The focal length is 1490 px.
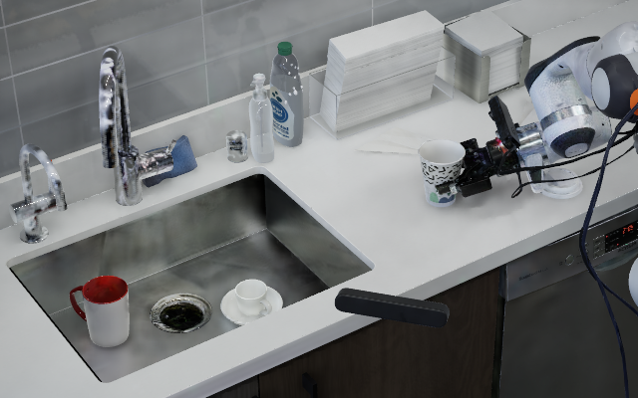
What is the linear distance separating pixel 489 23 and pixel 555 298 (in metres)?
0.648

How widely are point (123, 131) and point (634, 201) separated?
39.96 inches

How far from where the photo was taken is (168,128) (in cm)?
296.8

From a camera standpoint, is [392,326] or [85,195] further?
[85,195]

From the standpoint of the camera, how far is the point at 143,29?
9.298 feet

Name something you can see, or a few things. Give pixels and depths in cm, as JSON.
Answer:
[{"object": "clear pump soap bottle", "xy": [262, 110], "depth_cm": 296.5}, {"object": "clear towel holder", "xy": [355, 115], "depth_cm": 308.4}, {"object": "white mug", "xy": [100, 299], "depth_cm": 285.1}, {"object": "metal napkin dispenser", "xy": [469, 73], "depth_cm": 319.1}, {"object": "small chrome tap", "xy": [28, 210], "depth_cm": 278.2}, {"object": "tall chrome tap spout", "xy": [121, 143], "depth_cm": 284.6}]

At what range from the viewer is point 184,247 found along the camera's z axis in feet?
9.915

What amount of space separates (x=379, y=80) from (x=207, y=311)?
24.04 inches

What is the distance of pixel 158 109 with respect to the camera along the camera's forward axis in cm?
294.9

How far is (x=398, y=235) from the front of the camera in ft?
9.256

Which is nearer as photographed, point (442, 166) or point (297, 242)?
point (442, 166)

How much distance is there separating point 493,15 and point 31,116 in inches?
42.01

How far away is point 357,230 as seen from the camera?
9.305 feet

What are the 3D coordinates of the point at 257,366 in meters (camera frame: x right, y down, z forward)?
(-0.106, 0.289, 2.558)

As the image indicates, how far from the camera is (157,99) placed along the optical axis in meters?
2.935

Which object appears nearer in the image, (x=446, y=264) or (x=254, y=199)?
(x=446, y=264)

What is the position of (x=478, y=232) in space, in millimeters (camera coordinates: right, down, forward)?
(302, 63, 2825)

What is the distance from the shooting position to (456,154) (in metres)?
2.885
